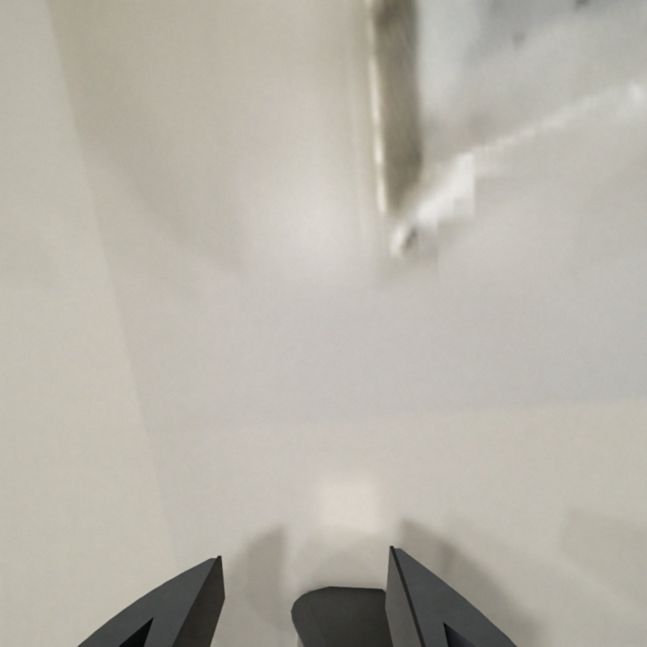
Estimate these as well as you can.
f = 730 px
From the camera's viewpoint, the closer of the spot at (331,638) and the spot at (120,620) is the spot at (120,620).
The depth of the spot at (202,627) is 12 centimetres.
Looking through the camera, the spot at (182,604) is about 11 centimetres away.
